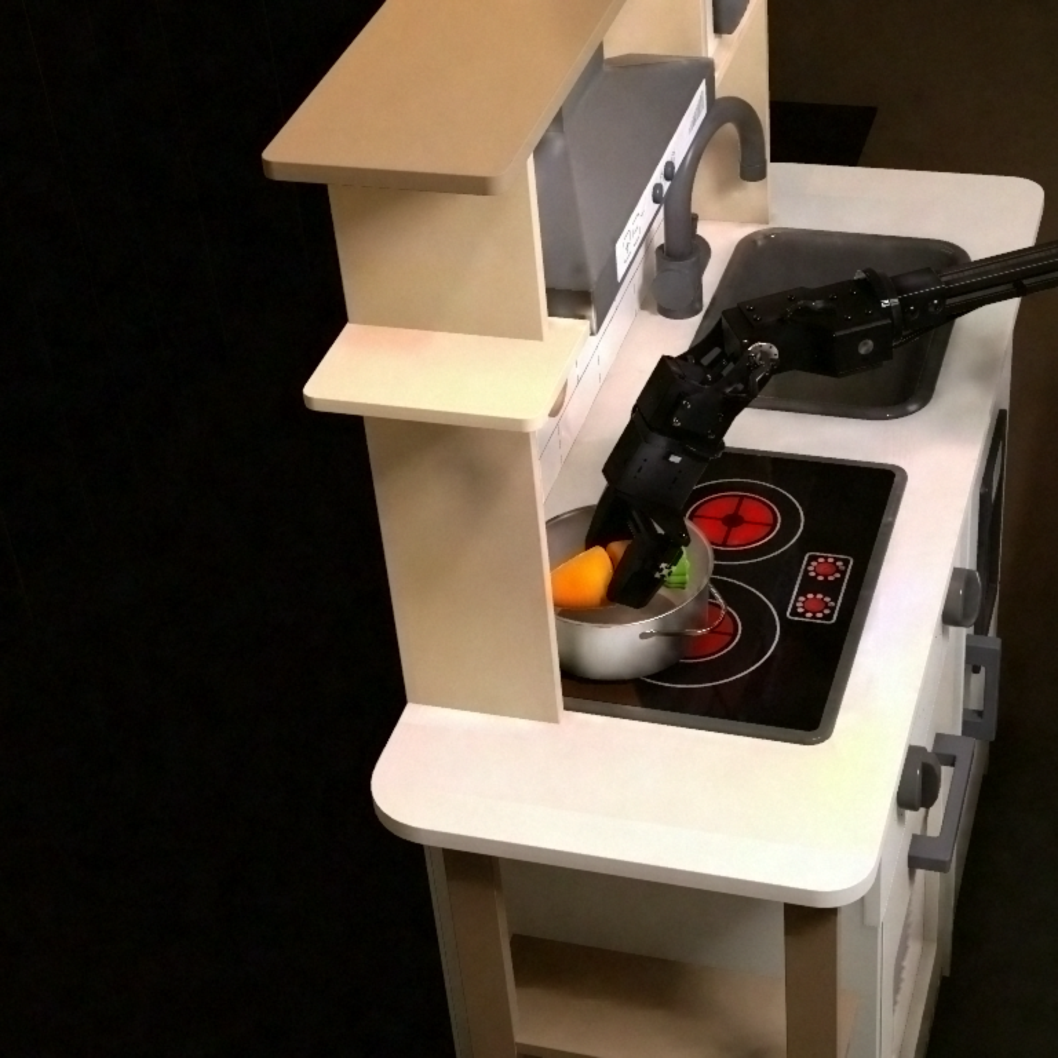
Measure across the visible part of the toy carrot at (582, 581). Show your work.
Real size ≈ 3.3 cm
Endpoints: (580, 554), (585, 608)
Apparent size = √((585 - 580)² + (608 - 554)²) = 54 px
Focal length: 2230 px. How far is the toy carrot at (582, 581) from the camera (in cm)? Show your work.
Depth = focal length · real size / apparent size = 2230 · 3.3 / 54 = 136.3 cm
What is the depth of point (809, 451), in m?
1.503
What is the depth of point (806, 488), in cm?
146.3
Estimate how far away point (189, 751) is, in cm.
213.7
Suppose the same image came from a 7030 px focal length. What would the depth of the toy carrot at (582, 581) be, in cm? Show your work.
Depth = focal length · real size / apparent size = 7030 · 3.3 / 54 = 429.6 cm
